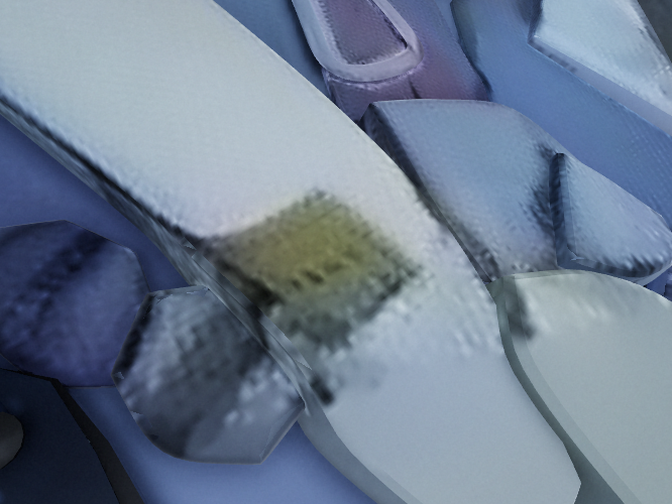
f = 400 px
Find the distance between the grey scrap located at column 190, row 387 and the camera.
about 8.2 cm
Find the distance between the dark purple scrap located at column 20, row 297 and the camera.
about 8.4 cm
Find the distance between the long cream block located at column 402, row 356 and the camera.
about 8.7 cm
Find the distance between pixel column 173, row 501 and the camera.
about 8.5 cm
Find the distance between pixel column 444, row 461 and the camera.
about 8.2 cm
Find the distance between pixel column 191, row 467 and the camera.
about 8.8 cm
What's the camera's distance to pixel column 47, row 338?
about 8.4 cm
